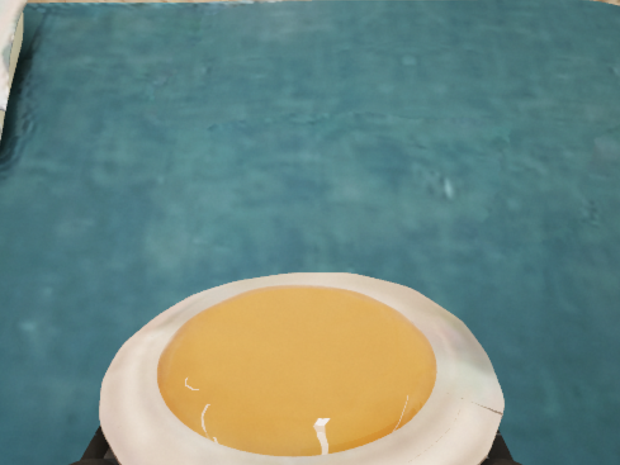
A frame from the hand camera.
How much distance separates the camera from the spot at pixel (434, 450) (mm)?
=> Around 143 millimetres.
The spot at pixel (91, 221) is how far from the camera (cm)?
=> That's 32.9 centimetres.
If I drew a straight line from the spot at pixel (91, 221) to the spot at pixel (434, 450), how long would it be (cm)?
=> roughly 22.9 centimetres
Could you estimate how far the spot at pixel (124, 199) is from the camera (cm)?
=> Approximately 33.7 centimetres.
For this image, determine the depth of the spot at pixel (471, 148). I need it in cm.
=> About 35.8 centimetres.
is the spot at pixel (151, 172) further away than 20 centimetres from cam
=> Yes
